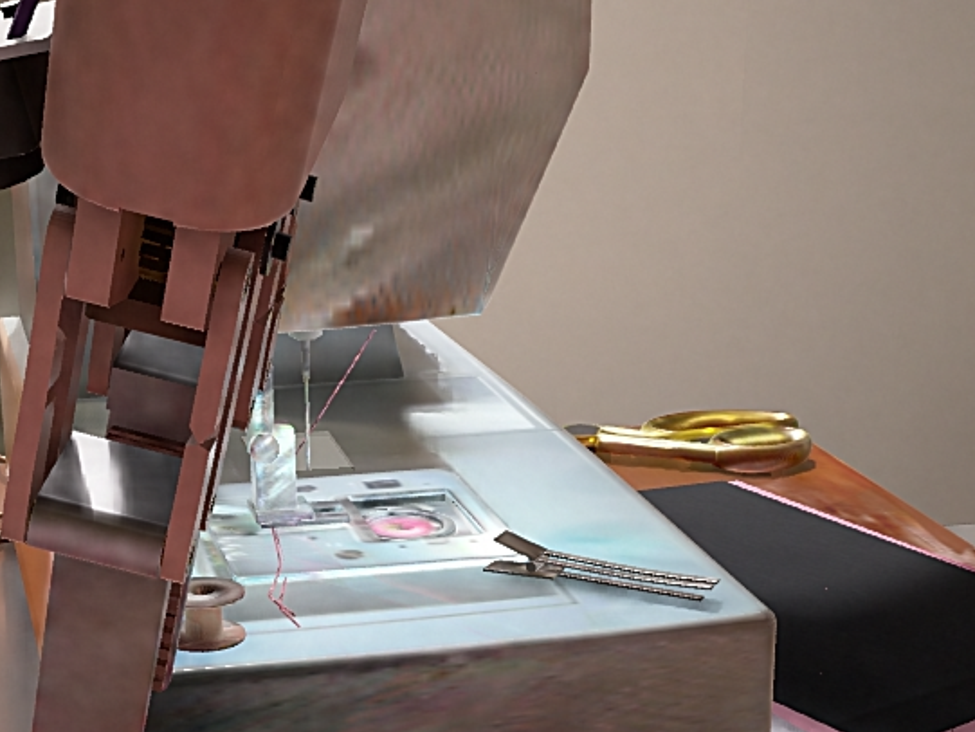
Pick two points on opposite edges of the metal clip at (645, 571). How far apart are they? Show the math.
Real size ≈ 5.0 cm
Edge pixels: (520, 554), (719, 582)
Size in the image = √((719 − 520)² + (582 − 554)²) = 201 px
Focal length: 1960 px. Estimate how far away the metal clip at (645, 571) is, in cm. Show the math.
Depth = focal length × real size ÷ size in the image = 1960 × 5.0 ÷ 201 = 48.8 cm
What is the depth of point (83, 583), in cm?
35.2
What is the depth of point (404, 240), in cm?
45.5
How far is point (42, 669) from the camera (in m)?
0.365
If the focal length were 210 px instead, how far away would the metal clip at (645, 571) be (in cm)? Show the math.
Depth = focal length × real size ÷ size in the image = 210 × 5.0 ÷ 201 = 5.2 cm
